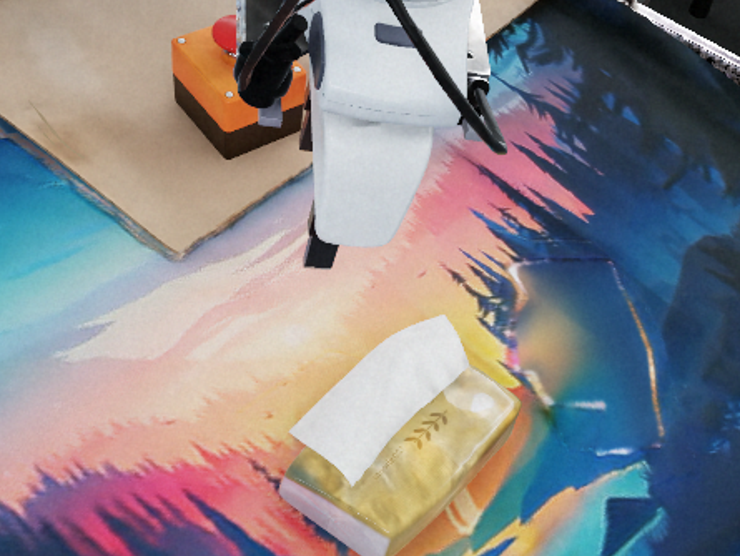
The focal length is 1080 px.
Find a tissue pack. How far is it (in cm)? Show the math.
Location: (361, 458)
Opposite edges: (312, 520), (474, 366)
Size in pixels = sqrt((474 - 312)^2 + (520 - 366)^2) = 224 px
Real size ≈ 14.3 cm
Depth = focal length * real size / size in pixels = 1080 * 14.3 / 224 = 68.9 cm
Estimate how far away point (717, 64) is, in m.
1.173
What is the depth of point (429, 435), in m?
0.663
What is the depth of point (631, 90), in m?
1.000
